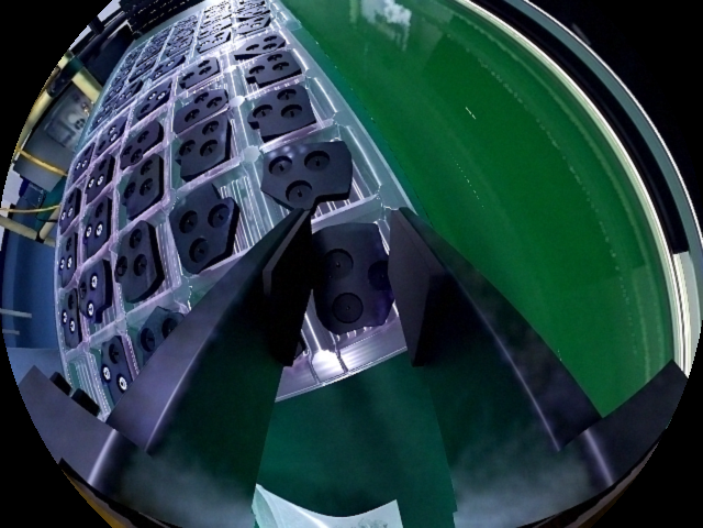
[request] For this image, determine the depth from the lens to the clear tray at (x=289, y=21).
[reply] approx. 16.3 centimeters
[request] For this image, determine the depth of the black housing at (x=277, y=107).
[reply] approx. 12.7 centimeters
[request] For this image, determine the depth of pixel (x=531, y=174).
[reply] approx. 13.1 centimeters
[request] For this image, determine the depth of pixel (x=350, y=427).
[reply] approx. 9.8 centimeters
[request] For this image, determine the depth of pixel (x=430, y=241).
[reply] approx. 5.7 centimeters
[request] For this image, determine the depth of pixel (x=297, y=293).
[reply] approx. 6.8 centimeters
